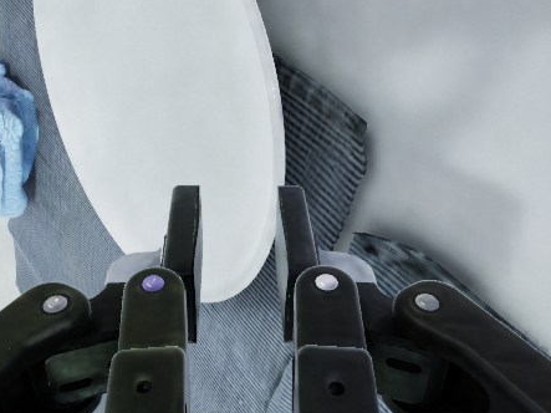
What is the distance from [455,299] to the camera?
0.12 m

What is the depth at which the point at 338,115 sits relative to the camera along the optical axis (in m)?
0.21

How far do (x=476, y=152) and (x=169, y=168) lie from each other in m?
0.16

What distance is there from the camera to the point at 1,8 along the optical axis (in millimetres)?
423

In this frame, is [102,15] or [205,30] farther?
[102,15]

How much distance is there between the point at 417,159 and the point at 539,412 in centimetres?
10.5

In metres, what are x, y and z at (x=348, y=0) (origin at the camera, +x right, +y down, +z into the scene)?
(0.023, -0.064, 0.193)

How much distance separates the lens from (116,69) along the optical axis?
30.5 centimetres

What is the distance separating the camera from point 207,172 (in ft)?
0.89

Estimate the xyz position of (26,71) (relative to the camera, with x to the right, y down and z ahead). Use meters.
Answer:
(-0.175, -0.095, 0.425)

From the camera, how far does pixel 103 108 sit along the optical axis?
32.5 centimetres

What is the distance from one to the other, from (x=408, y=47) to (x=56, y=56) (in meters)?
0.22

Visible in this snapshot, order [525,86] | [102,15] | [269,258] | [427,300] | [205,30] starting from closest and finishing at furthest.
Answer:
[427,300] < [525,86] < [205,30] < [269,258] < [102,15]

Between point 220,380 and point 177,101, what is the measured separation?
15.9 cm

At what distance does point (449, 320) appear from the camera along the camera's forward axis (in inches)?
4.60

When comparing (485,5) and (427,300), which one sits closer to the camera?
(427,300)

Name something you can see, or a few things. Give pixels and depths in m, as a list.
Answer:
- blue cloth (13, 133): 0.398 m

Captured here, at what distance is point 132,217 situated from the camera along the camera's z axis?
1.068ft
